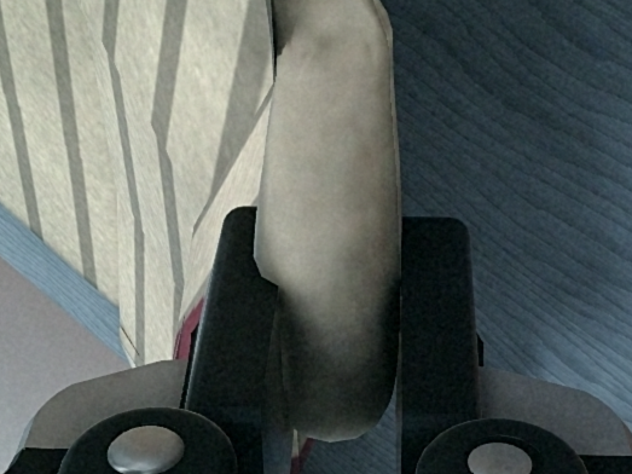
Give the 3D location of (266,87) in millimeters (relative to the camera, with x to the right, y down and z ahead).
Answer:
(-9, -26, 218)

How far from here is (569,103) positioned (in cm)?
20.6

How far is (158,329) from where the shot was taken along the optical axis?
14.16 inches

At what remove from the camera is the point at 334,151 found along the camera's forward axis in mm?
108

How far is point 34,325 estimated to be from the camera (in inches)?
33.25

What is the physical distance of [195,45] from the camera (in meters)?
0.236

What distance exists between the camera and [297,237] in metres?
0.108

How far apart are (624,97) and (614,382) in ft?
0.238

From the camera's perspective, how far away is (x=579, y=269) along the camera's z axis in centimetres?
23.2

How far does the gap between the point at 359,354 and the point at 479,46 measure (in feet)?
0.367

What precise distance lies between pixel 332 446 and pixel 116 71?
0.136m

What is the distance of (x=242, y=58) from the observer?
219mm

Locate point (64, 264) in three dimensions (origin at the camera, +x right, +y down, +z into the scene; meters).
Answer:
(-0.085, 0.009, 0.432)

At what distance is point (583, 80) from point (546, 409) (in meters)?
0.111

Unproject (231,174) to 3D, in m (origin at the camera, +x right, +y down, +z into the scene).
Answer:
(-0.015, -0.011, 0.230)

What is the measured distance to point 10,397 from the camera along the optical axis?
101.4 cm
